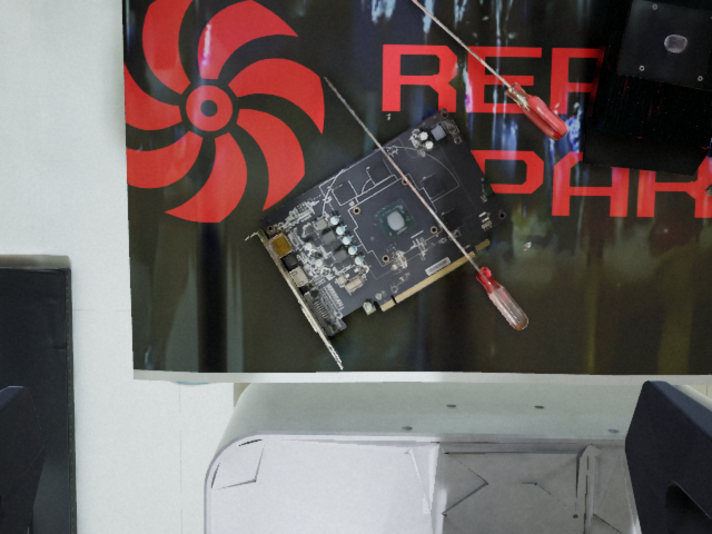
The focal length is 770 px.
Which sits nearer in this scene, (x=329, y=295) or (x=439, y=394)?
(x=329, y=295)

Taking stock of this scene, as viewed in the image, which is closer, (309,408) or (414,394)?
(309,408)

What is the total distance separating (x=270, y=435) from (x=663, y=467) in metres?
0.538

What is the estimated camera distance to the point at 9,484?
0.105m

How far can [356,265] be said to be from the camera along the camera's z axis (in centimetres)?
60.8

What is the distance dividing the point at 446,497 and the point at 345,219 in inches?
9.52

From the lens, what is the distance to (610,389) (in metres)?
0.763

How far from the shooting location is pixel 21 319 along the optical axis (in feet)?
2.727

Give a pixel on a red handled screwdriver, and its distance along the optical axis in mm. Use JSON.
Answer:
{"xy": [533, 109], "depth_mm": 587}

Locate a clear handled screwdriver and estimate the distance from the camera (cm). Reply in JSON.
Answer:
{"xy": [518, 314], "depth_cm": 60.8}

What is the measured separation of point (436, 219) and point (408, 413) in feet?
0.593

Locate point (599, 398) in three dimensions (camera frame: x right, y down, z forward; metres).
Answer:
(0.230, 0.125, 0.732)

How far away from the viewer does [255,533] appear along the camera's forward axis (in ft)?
2.064

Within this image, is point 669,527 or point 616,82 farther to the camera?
point 616,82

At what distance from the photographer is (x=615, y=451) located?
629mm

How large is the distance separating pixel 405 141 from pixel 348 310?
0.139m

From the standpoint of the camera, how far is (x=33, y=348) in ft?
2.741

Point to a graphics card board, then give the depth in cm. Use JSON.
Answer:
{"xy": [332, 236], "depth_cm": 59.7}

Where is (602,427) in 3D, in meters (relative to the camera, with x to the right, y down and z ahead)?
(0.206, 0.135, 0.647)

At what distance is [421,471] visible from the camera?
2.060 ft
